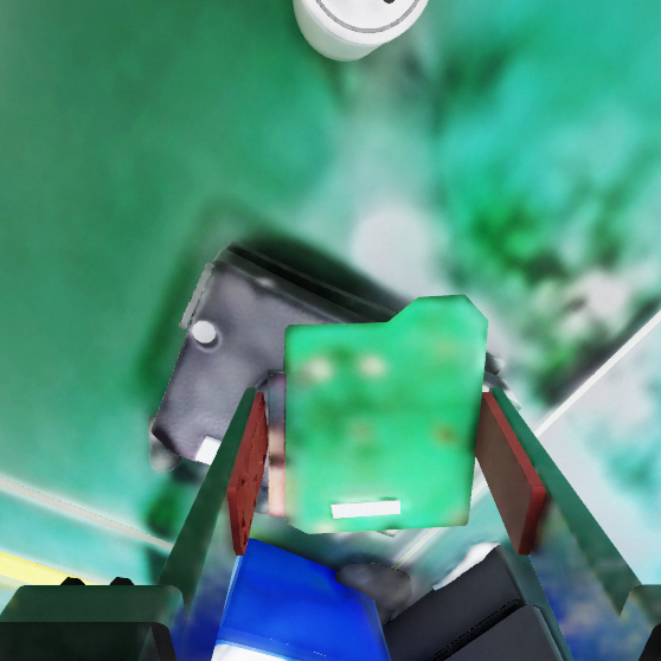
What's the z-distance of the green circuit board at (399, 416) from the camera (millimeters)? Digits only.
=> 139
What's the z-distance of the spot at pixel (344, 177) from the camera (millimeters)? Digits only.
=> 192
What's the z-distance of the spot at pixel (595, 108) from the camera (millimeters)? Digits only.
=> 186
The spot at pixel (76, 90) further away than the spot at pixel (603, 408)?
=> No.
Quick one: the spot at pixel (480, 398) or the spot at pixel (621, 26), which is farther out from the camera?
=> spot at pixel (621, 26)
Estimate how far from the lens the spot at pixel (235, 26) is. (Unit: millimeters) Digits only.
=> 169
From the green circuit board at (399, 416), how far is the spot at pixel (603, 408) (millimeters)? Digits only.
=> 167
